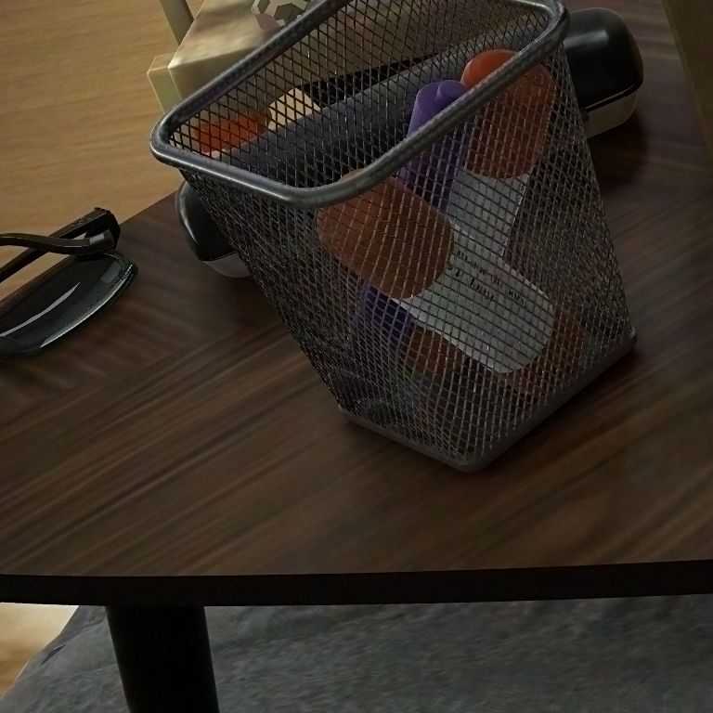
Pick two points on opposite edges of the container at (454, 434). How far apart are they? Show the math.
Physical size ≈ 13.5 cm
Opposite edges: (308, 10), (583, 387)
Size in pixels = sqrt((583 - 308)^2 + (387 - 10)^2) = 467 px
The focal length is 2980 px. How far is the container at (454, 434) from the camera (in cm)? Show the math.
Depth = focal length * physical size / size in pixels = 2980 * 13.5 / 467 = 86.1 cm
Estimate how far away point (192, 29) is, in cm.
164.5
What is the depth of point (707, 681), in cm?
148.1
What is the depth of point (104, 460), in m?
0.911
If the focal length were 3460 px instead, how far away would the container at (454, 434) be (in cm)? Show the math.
Depth = focal length * physical size / size in pixels = 3460 * 13.5 / 467 = 100.0 cm
